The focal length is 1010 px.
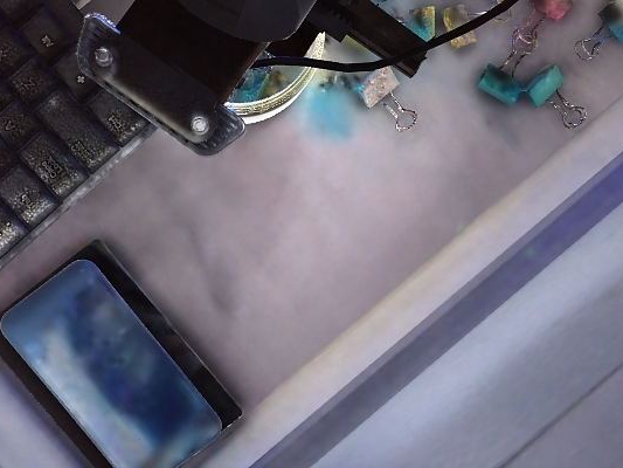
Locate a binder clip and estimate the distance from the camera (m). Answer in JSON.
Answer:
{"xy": [544, 81], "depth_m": 0.581}

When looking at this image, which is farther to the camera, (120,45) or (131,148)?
(131,148)

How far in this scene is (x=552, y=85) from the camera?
0.586m

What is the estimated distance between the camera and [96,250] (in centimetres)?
55.1

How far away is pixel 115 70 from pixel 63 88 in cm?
10.1

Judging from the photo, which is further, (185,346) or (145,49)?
(185,346)

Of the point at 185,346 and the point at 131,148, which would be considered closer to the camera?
the point at 131,148

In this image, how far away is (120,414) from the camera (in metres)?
0.536

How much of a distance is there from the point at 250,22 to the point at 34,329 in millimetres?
258

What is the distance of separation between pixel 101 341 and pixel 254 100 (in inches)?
6.05

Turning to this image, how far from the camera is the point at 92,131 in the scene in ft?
1.608

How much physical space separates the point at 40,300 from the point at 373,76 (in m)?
0.219

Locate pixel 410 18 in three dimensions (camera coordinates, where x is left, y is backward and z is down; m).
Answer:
(-0.057, -0.579, -0.123)

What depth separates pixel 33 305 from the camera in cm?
53.0

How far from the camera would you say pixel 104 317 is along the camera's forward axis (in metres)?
0.533

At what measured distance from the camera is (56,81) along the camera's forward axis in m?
0.489

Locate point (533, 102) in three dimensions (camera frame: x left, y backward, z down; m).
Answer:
(-0.129, -0.588, -0.076)

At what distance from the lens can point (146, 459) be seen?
0.538 meters
